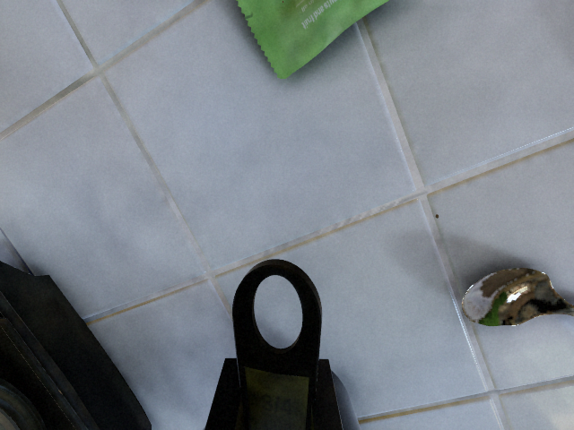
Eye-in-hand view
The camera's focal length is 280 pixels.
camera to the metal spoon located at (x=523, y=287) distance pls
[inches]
4.9
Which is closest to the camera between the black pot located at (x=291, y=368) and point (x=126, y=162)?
black pot located at (x=291, y=368)
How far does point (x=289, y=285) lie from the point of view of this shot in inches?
5.6
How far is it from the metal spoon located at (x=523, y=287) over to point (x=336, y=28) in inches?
5.2
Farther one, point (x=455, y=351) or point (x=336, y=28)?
point (x=455, y=351)
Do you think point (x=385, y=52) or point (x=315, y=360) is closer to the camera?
point (x=315, y=360)
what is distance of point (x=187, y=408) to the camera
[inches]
7.1
